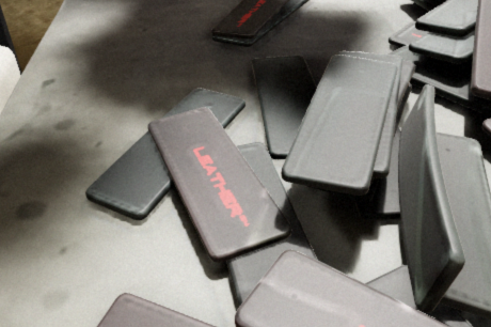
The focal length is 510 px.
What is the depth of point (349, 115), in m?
0.146
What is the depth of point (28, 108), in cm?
20.2
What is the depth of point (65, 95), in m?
0.206
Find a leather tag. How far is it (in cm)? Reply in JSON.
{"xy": [221, 178], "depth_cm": 14.8}
